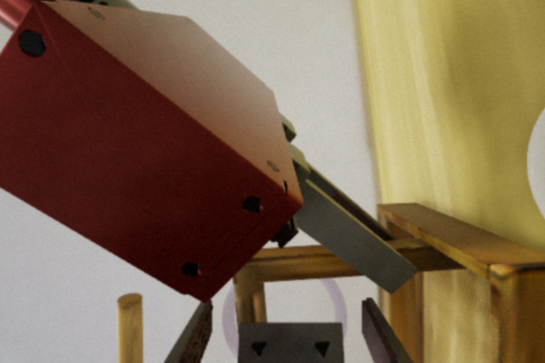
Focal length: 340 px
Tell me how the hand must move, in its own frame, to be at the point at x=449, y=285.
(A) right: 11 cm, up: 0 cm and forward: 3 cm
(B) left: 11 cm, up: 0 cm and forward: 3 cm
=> A
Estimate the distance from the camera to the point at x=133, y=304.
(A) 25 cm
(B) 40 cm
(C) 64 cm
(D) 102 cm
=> A
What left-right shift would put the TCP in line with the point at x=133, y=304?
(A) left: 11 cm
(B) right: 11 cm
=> A
